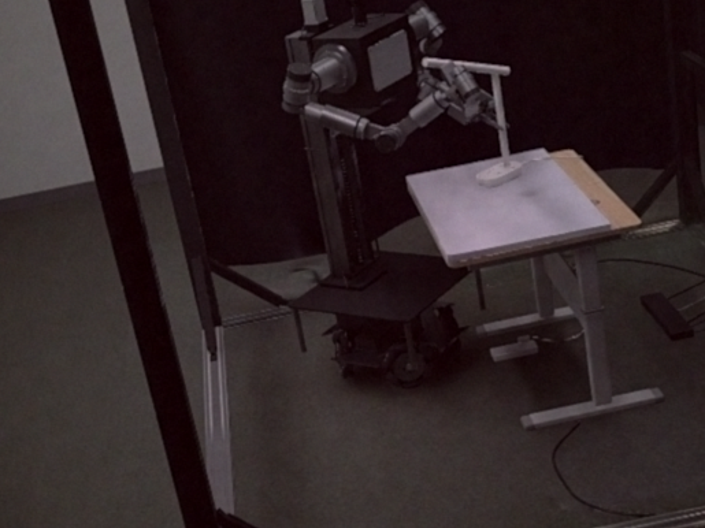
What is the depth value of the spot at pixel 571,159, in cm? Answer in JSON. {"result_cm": 464}
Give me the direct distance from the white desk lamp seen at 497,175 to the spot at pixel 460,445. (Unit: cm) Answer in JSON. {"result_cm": 91}
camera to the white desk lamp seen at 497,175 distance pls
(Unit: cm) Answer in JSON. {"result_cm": 446}
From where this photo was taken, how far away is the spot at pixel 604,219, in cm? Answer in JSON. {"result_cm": 403}
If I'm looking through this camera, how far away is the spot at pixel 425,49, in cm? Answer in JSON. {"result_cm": 466}
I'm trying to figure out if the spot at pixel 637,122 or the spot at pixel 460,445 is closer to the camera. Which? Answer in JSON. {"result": "spot at pixel 460,445"}
